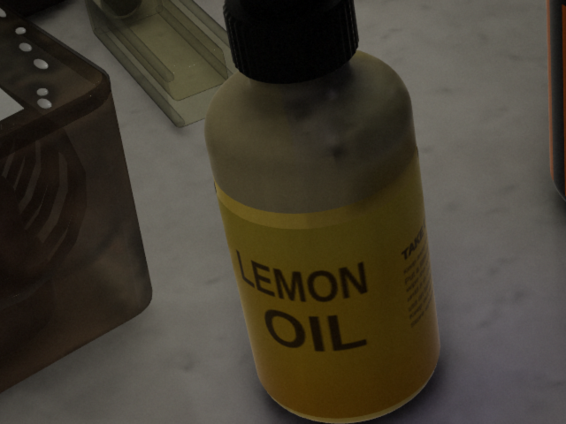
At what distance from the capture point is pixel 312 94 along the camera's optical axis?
0.278m

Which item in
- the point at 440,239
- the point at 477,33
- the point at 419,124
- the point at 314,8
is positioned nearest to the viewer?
the point at 314,8

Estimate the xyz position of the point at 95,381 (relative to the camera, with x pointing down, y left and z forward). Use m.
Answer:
(0.045, 0.049, 0.350)

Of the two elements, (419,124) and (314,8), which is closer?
(314,8)

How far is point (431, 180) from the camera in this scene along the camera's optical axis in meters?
0.398

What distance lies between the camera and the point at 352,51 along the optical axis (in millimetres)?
277

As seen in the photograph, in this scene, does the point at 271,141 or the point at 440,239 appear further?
the point at 440,239

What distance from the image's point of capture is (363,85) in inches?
11.18

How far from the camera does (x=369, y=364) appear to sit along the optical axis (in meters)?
0.308

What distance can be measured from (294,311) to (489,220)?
9.9 centimetres

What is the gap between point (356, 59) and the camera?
0.961 feet

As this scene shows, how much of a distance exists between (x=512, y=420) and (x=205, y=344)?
86 mm

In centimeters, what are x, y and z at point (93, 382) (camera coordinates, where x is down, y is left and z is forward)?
(4.5, 5.0, 35.0)

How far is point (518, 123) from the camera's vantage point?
415 mm

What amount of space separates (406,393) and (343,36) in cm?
9.3

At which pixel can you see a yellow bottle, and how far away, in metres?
(343,336), 0.302 metres

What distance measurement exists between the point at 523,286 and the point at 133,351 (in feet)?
0.347

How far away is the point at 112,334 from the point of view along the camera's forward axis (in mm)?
364
